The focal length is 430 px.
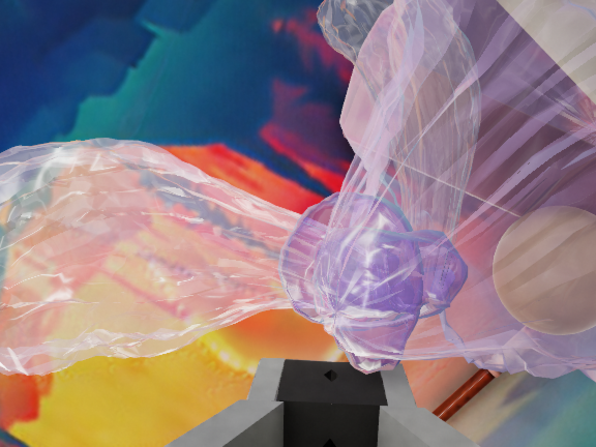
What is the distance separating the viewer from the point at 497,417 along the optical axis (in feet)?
0.77

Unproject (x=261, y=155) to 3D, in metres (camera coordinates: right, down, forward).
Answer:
(-0.018, -0.034, 0.216)

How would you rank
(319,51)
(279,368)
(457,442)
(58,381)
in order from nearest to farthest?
(457,442)
(279,368)
(319,51)
(58,381)

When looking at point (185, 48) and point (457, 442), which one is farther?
point (185, 48)

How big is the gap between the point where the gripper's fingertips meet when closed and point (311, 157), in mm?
140

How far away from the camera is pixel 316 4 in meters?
0.20

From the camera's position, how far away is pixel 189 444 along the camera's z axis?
0.06 meters

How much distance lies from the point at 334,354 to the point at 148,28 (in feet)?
0.62

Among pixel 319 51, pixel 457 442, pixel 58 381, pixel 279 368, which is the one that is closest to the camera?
pixel 457 442

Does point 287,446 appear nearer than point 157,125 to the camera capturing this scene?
Yes

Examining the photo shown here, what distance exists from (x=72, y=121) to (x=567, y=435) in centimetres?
31.2

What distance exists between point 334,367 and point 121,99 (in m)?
0.18

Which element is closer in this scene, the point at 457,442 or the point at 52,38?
the point at 457,442

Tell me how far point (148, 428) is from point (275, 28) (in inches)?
8.93

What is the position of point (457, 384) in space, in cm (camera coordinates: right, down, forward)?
(8.8, 8.8, 23.1)

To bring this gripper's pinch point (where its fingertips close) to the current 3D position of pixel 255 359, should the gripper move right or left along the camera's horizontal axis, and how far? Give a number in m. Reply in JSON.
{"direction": "left", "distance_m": 0.030}

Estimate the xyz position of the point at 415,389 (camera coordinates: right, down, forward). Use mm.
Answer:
(65, 92, 234)

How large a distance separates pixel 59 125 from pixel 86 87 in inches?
0.94

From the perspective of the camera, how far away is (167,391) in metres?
0.24

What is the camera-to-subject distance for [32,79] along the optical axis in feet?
0.71

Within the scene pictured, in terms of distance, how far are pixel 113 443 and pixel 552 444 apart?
9.82 inches

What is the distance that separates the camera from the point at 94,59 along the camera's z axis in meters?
0.21

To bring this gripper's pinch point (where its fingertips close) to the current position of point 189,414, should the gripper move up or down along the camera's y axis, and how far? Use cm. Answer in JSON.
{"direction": "down", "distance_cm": 7.2}

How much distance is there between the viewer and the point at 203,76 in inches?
8.30

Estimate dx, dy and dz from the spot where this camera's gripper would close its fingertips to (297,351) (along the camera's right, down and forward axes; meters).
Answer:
(-0.007, 0.034, 0.142)

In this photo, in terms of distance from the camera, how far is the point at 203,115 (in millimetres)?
214

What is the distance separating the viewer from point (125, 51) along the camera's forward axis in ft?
0.69
